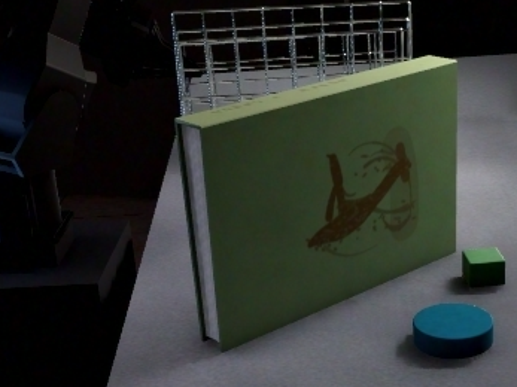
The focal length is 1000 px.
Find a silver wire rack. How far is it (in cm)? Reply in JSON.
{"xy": [184, 88], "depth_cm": 107.2}
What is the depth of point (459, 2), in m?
2.732
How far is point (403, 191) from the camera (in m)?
0.750
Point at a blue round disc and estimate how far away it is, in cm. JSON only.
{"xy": [443, 340], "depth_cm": 64.5}
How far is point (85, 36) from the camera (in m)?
1.058
